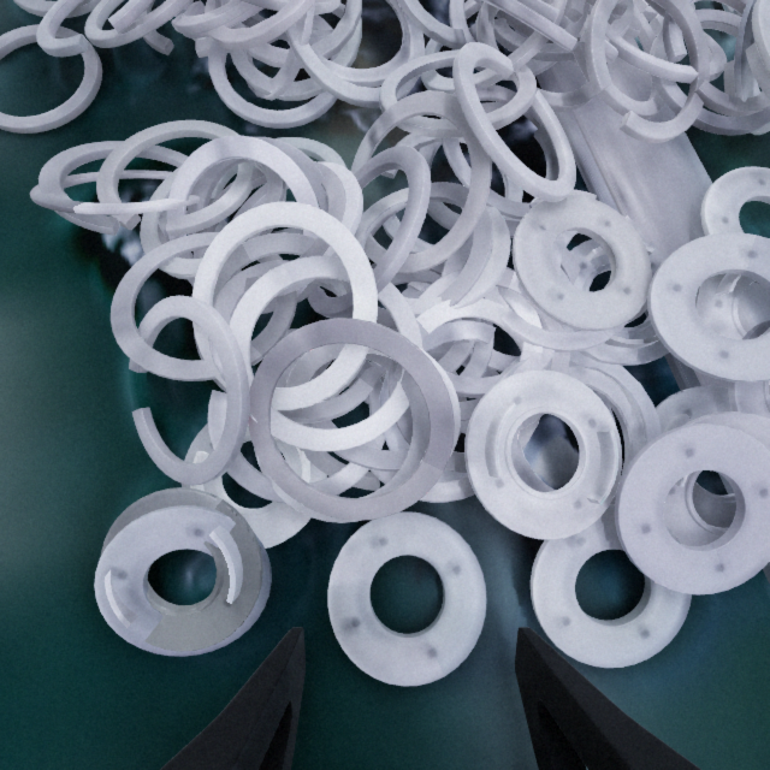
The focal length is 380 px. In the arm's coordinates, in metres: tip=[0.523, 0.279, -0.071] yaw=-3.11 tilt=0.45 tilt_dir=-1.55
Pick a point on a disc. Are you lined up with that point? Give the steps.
Disc: pixel (351, 576)
Going straight down, the gripper lands at: (407, 625)
Gap right in the picture ≈ -0.017 m
Gap up in the picture ≈ 0.016 m
Picture right, in the arm's axes = (cos(yaw), sin(yaw)) = (cos(-3.11), sin(-3.11)) = (-1.000, -0.032)
Picture up, in the arm's axes = (-sin(yaw), cos(yaw)) = (0.032, -1.000)
Move = gap right * picture right + gap up * picture up = -0.017 * (-1.000, -0.032) + 0.016 * (0.032, -1.000) = (0.018, -0.015) m
New position = tip + move = (0.523, 0.279) + (0.018, -0.015) = (0.541, 0.264) m
Distance to move = sqrt(0.018^2 + (-0.015)^2) = 0.023 m
Lined up (within 0.02 m)? 0.023 >= 0.02, so no
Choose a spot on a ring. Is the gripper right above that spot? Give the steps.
Ring: pixel (288, 477)
Going straight down, the gripper lands at: (407, 625)
Gap right in the picture ≈ -0.032 m
Gap up in the picture ≈ 0.044 m
Picture right, in the arm's axes = (cos(yaw), sin(yaw)) = (cos(-3.11), sin(-3.11)) = (-1.000, -0.032)
Picture up, in the arm's axes = (-sin(yaw), cos(yaw)) = (0.032, -1.000)
Move = gap right * picture right + gap up * picture up = -0.032 * (-1.000, -0.032) + 0.044 * (0.032, -1.000) = (0.033, -0.043) m
New position = tip + move = (0.523, 0.279) + (0.033, -0.043) = (0.556, 0.236) m
Distance to move = sqrt(0.033^2 + (-0.043)^2) = 0.054 m
Lined up (within 0.02 m)? 0.054 >= 0.02, so no
